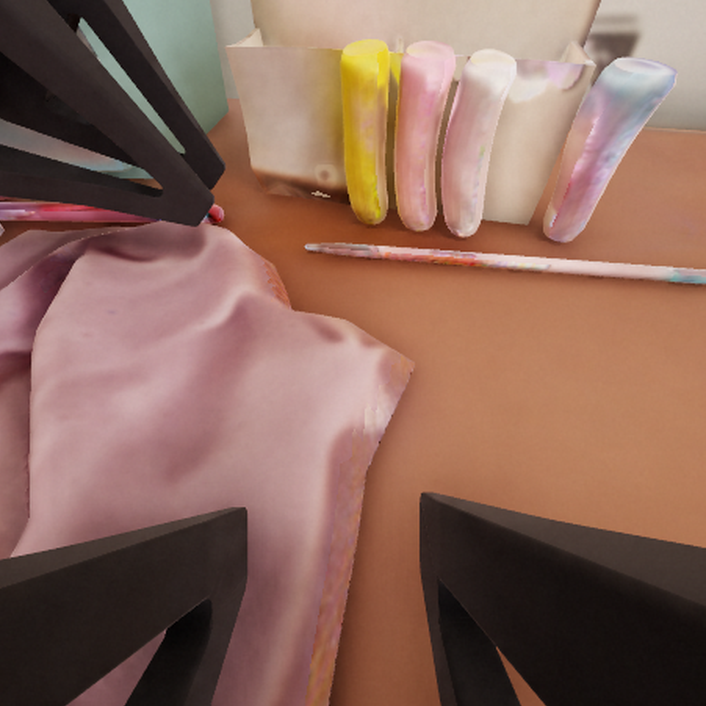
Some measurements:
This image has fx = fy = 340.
Question: need width of the standing white marker near (473, 115)
No need to be exact.
Answer: 2 cm

Question: Edge to edge, how wide is the standing marker near (620, 122)? No need to be exact.
Answer: 2 cm

Question: What's the range from the camera to the standing pink marker near (414, 177)? No need to be exact.
Answer: 15 cm

